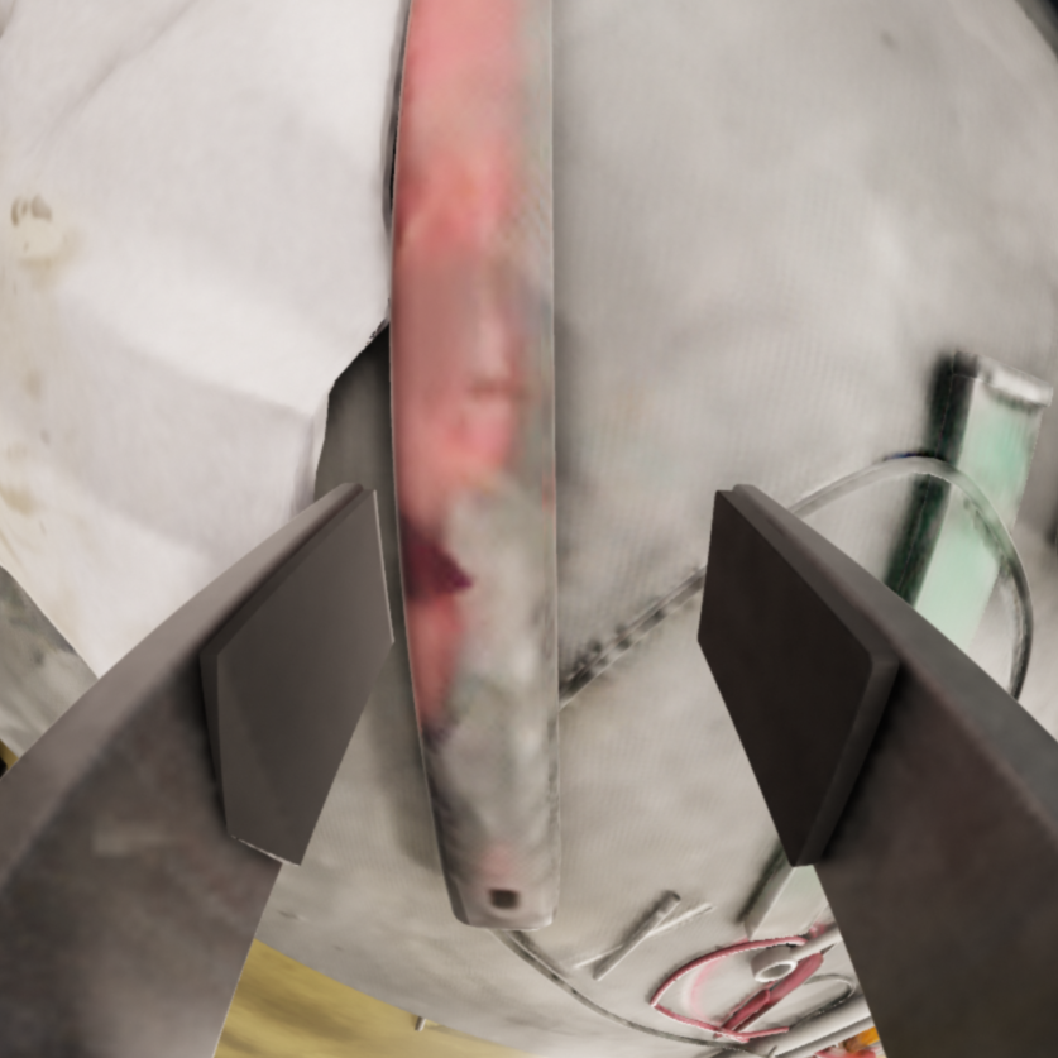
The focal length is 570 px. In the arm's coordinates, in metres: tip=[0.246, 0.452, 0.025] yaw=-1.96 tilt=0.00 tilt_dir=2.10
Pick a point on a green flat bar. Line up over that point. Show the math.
Green flat bar: at (997, 401)
Going straight down, the gripper lands at: (547, 550)
Gap right in the picture ≈ 0.098 m
Gap up in the picture ≈ 0.036 m
Picture right, in the arm's axes = (cos(yaw), sin(yaw)) = (cos(-1.96), sin(-1.96)) = (-0.379, -0.925)
Picture up, in the arm's axes = (-sin(yaw), cos(yaw)) = (0.925, -0.379)
Move = gap right × picture right + gap up × picture up = 0.098 × (-0.379, -0.925) + 0.036 × (0.925, -0.379) = (-0.004, -0.104) m
Goal = tip + move = (0.246, 0.452) + (-0.004, -0.104) = (0.242, 0.348) m
Length of the move = √((-0.004)² + (-0.104)²) = 0.104 m
Lined up to begin with (within 0.02 m)? 0.104 ≥ 0.02, so no
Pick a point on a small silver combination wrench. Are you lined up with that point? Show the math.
Small silver combination wrench: at (770, 960)
Going straight down, the gripper lands at: (547, 550)
Gap right in the picture ≈ 0.093 m
Gap up in the picture ≈ -0.184 m
Picture right, in the arm's axes = (cos(yaw), sin(yaw)) = (cos(-1.96), sin(-1.96)) = (-0.379, -0.925)
Picture up, in the arm's axes = (-sin(yaw), cos(yaw)) = (0.925, -0.379)
Move = gap right × picture right + gap up × picture up = 0.093 × (-0.379, -0.925) + (-0.184) × (0.925, -0.379) = (-0.205, -0.016) m
Goal = tip + move = (0.246, 0.452) + (-0.205, -0.016) = (0.041, 0.436) m
Length of the move = √((-0.205)² + (-0.016)²) = 0.206 m
Lined up (within 0.02 m)? 0.206 ≥ 0.02, so no
